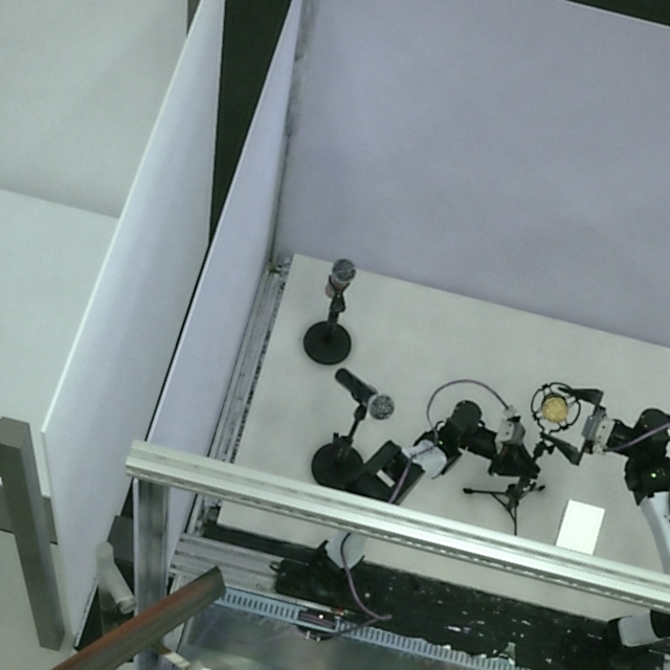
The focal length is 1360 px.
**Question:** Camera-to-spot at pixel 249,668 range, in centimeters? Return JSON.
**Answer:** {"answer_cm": 270}

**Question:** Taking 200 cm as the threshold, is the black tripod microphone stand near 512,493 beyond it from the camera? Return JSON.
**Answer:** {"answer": true}

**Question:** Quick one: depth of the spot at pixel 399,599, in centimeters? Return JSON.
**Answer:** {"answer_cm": 281}

